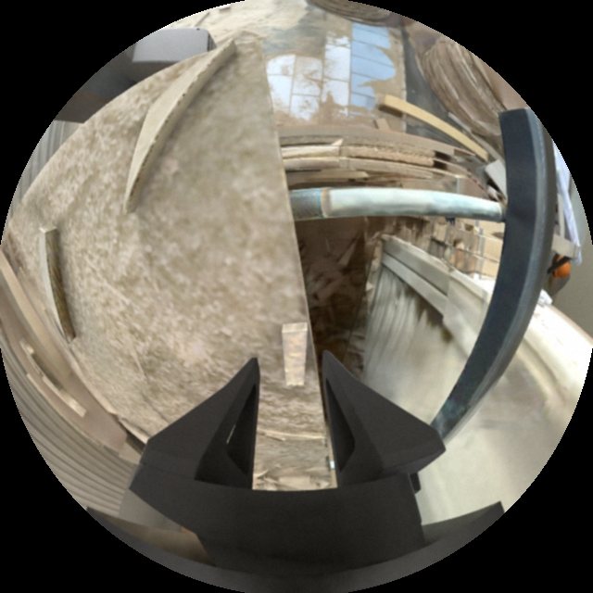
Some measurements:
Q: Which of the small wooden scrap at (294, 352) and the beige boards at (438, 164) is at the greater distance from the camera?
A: beige boards
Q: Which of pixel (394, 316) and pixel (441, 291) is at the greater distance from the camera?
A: pixel (394, 316)
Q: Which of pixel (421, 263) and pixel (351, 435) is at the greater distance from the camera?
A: pixel (421, 263)
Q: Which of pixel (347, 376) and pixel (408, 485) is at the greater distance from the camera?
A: pixel (347, 376)
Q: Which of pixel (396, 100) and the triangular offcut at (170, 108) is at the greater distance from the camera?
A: pixel (396, 100)
